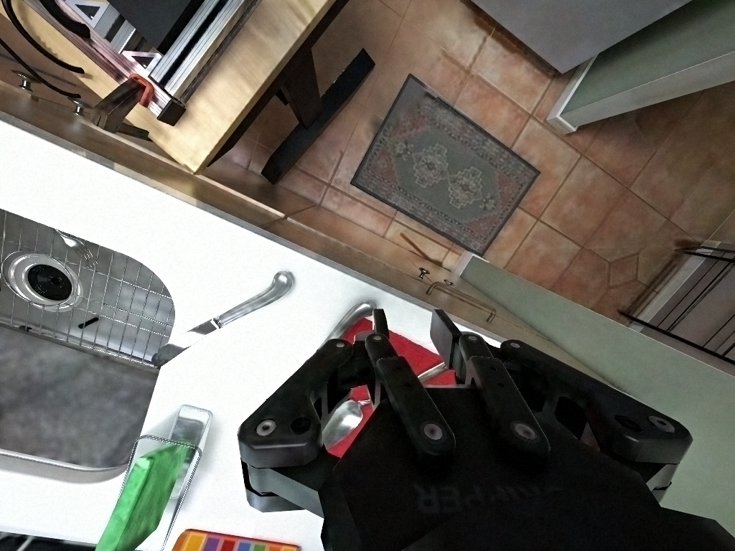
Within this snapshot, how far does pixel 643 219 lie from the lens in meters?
1.337

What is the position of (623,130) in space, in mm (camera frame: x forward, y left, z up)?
(1174, -1256, 713)

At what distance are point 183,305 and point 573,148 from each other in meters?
1.662

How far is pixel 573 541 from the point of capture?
0.030 meters

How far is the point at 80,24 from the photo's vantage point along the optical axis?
0.326m

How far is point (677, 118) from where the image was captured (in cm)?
118.1

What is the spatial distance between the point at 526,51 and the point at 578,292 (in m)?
1.291

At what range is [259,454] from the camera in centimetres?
6.5

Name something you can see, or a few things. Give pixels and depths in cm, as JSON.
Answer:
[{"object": "sink rack", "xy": [2, 269], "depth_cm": 46.8}, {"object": "silver knife", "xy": [192, 338], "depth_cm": 31.7}]

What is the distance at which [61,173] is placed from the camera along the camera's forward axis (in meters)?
0.250

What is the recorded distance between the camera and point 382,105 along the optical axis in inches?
41.13

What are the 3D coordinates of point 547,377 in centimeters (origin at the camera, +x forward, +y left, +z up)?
(10.0, -7.5, -4.2)

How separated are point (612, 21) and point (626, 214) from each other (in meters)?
0.979

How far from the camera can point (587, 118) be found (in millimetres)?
1018

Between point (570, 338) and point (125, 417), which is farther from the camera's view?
point (570, 338)

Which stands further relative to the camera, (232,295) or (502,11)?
(502,11)

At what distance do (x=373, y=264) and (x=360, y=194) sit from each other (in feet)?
2.403

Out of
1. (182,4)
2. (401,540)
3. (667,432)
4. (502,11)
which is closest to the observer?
(401,540)
